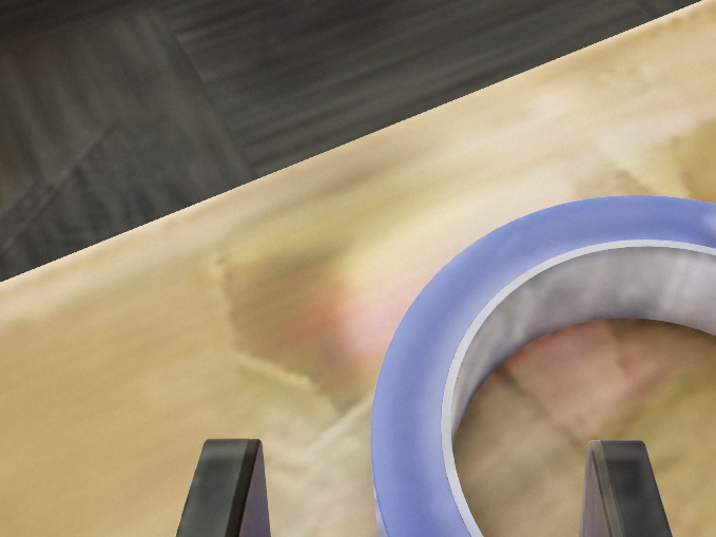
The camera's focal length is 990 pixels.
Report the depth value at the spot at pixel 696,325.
0.20 m
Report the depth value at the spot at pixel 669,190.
0.23 m
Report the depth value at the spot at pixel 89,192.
1.23 m
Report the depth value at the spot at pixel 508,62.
1.33 m
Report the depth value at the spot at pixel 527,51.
1.35 m
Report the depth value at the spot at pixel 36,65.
1.37 m
